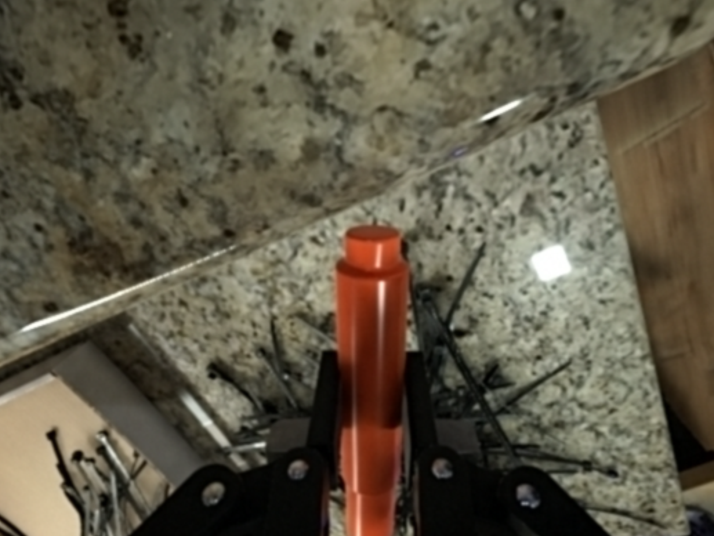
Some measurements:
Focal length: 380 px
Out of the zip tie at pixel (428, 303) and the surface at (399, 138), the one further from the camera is the zip tie at pixel (428, 303).
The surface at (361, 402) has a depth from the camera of 11.8 cm.
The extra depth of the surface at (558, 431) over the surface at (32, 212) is 16.7 cm.
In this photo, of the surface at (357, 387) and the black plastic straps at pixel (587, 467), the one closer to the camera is the surface at (357, 387).
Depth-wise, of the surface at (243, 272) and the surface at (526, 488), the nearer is the surface at (526, 488).
